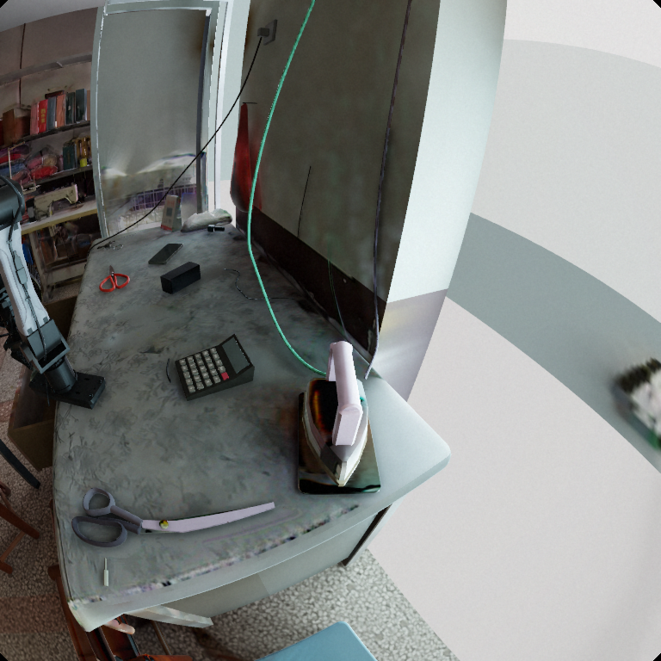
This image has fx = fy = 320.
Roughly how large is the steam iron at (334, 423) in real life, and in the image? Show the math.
Physical span ≈ 21.7 cm
Opposite edges: (334, 342), (334, 481)
Span in the image = 481 - 342 = 139 px
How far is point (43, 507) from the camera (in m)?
0.883
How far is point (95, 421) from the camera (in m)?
0.465
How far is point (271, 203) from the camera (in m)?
1.005
